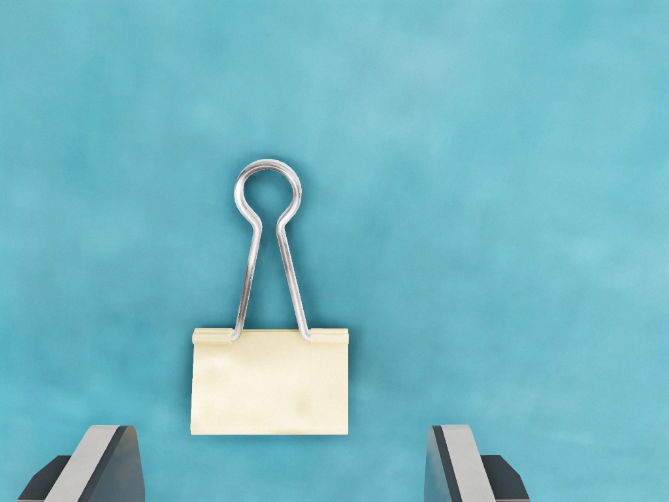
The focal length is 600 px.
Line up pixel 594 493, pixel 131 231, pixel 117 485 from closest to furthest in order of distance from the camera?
pixel 117 485 < pixel 131 231 < pixel 594 493

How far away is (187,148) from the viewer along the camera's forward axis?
117 millimetres

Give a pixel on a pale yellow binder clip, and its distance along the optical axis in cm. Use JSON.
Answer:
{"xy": [273, 384], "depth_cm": 12.8}

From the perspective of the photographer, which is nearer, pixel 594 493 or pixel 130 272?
pixel 130 272

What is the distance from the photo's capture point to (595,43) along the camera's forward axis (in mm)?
112

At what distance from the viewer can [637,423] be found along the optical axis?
0.14m

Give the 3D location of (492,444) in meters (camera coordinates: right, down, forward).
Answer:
(0.038, 0.047, 0.145)

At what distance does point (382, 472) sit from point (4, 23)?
0.13m

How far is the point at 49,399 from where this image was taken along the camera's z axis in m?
0.14

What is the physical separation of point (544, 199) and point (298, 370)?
0.06 meters

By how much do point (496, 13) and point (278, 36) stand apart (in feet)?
0.13

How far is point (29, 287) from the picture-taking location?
0.13 metres

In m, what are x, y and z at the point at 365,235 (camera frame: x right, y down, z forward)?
(0.006, -0.003, 0.124)

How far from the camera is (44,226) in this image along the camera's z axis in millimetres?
122

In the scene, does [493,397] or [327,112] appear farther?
[493,397]

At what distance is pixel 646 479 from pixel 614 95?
97mm

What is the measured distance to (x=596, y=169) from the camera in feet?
0.40

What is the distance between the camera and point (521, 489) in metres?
0.10
